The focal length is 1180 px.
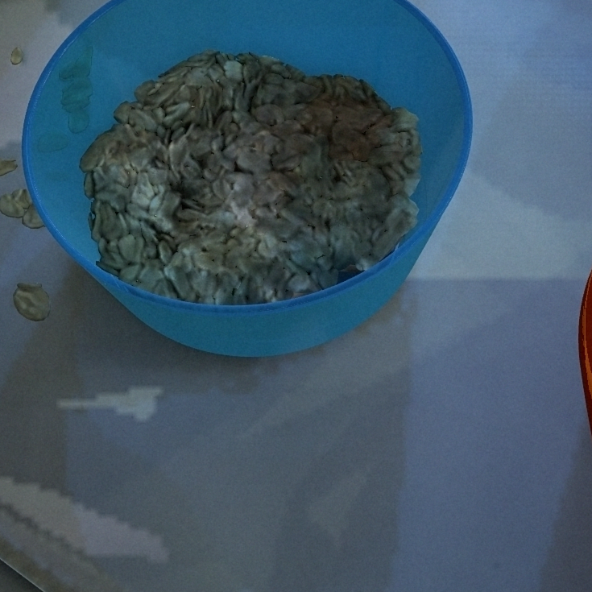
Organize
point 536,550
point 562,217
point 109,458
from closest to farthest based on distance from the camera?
point 536,550
point 109,458
point 562,217

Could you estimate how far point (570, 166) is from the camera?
14.03 inches

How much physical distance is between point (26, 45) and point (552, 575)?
240mm

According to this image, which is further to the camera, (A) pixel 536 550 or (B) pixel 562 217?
(B) pixel 562 217

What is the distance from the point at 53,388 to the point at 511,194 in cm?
14.5

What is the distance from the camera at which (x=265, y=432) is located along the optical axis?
1.042 ft

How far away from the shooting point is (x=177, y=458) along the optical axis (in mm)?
316

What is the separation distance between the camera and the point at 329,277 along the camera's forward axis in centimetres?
33.1

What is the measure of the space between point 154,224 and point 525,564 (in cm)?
13.8

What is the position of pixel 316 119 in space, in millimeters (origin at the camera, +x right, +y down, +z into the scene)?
(6, -53, 352)

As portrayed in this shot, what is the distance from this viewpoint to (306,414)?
31.9cm

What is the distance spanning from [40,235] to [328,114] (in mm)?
94

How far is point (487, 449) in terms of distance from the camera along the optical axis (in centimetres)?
31.1

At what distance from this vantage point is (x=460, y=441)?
313mm

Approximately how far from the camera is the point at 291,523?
30.5 cm

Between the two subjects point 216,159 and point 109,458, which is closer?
point 109,458

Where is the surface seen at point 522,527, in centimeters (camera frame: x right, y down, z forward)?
(5.8, 5.9, 30.0)
